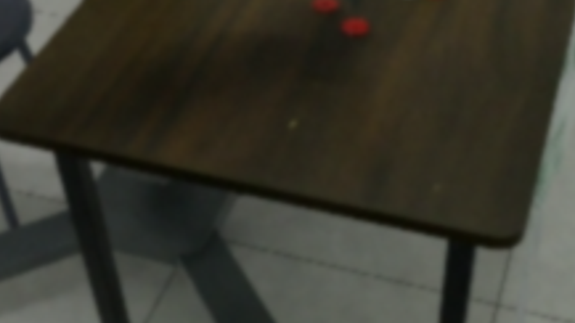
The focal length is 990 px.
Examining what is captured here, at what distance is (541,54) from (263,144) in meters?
0.345

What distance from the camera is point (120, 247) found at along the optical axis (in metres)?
1.796

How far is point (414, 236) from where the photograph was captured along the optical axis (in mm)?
1928

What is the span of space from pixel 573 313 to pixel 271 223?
1.971 feet

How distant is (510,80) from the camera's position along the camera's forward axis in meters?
1.098

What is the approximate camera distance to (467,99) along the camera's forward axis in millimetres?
1077

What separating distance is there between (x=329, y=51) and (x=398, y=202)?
25.6 centimetres

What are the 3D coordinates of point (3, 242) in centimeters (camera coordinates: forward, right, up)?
(178.5, -51.5, -14.7)

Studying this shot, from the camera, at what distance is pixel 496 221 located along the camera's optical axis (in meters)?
0.943

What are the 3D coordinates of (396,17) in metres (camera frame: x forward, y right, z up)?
(1.195, 0.131, 0.174)

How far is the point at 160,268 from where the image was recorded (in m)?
1.894

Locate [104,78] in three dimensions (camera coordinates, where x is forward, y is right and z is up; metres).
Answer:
(1.131, -0.209, 0.095)

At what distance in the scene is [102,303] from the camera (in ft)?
4.412

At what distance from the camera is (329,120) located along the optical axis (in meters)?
1.061

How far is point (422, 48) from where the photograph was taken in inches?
45.14
